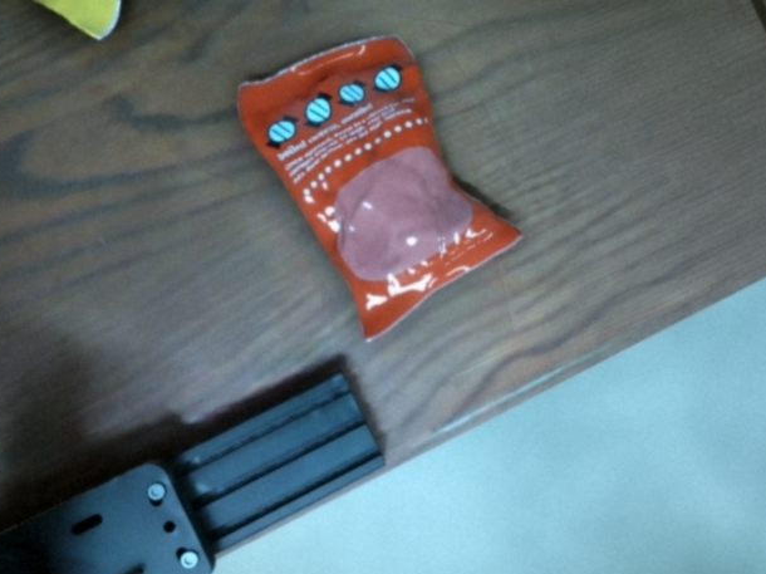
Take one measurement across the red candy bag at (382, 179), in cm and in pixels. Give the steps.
Physical size ≈ 15.6 cm
Opposite edges: (312, 56), (443, 286)
Size in the image = √((443 − 312)² + (286 − 56)²) = 265 px
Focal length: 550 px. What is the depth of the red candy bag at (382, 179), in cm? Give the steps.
Distance from the camera = focal length × physical size / size in the image = 550 × 15.6 / 265 = 32.4 cm
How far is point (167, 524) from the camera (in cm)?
29.0
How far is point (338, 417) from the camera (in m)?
0.313
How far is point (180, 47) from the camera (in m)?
0.331
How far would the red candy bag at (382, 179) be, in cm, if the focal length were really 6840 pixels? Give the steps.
Distance from the camera = focal length × physical size / size in the image = 6840 × 15.6 / 265 = 402.7 cm
